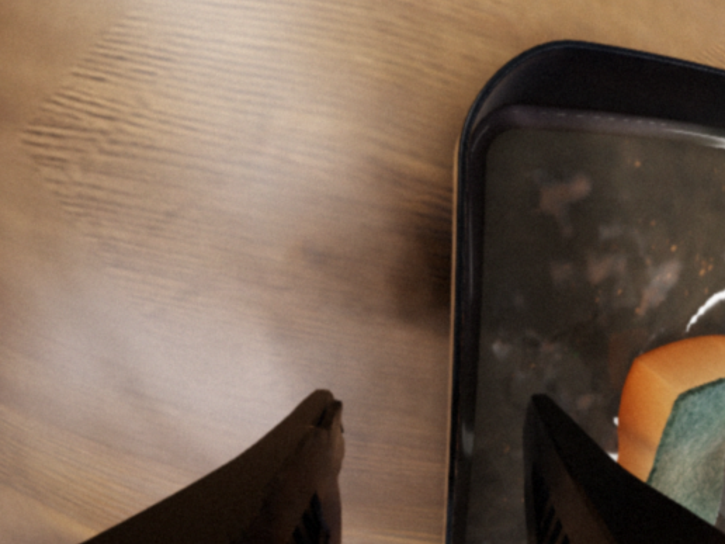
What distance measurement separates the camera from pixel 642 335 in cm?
12.2

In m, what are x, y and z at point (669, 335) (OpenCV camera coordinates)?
(0.099, 0.022, 0.121)

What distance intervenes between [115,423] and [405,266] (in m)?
0.119

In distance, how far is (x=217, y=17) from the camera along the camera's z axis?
106 mm

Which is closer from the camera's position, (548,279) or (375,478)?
(548,279)

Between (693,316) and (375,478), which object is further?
(375,478)

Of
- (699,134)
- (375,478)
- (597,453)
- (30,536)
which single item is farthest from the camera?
(30,536)

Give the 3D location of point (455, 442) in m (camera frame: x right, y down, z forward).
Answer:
(0.019, 0.036, 0.089)

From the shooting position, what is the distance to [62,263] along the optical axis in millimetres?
126

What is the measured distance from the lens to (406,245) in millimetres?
124

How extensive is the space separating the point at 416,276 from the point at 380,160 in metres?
0.034

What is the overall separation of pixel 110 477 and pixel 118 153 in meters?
0.124

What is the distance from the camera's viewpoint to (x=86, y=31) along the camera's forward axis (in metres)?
0.106

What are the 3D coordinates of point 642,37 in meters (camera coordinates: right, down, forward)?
(0.084, -0.072, 0.105)

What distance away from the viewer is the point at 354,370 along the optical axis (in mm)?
134

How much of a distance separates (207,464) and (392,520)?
71 mm

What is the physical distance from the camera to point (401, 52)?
0.358 feet

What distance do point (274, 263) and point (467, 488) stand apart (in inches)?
3.80

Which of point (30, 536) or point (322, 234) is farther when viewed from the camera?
point (30, 536)

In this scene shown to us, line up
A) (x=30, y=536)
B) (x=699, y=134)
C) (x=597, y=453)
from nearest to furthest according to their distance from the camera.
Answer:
(x=597, y=453) < (x=699, y=134) < (x=30, y=536)

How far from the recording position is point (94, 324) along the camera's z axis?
5.17 inches

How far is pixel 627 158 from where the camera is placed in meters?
0.107

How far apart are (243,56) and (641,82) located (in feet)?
0.329
